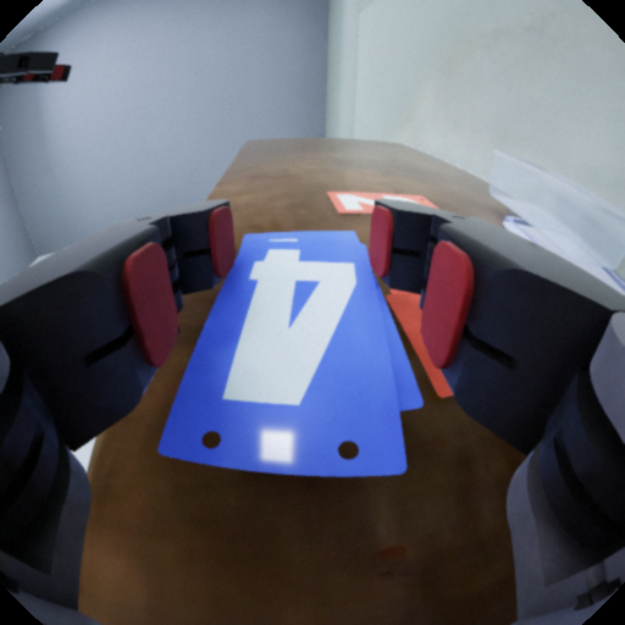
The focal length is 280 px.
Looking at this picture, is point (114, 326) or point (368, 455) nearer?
point (114, 326)

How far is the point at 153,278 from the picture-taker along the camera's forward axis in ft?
0.24

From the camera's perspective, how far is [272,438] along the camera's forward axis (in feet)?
0.27

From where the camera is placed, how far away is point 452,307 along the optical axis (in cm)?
6.7

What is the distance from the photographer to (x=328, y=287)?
0.14m

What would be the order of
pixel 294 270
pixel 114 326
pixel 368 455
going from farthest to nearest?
pixel 294 270 → pixel 368 455 → pixel 114 326

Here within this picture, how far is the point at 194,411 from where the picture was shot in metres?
0.09

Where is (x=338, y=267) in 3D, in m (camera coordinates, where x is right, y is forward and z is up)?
(0.014, 0.154, 0.024)

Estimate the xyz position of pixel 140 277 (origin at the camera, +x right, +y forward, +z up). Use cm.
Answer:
(-4.5, 6.4, 0.9)

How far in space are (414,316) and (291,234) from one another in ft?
0.32

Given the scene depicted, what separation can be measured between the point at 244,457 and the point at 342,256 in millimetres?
122

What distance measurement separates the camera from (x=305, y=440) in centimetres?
8.2

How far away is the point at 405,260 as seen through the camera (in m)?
0.12

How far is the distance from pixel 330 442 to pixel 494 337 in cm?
5.6

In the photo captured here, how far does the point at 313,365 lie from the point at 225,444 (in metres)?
0.04

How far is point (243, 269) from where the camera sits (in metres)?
0.15

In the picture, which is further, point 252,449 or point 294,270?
point 294,270
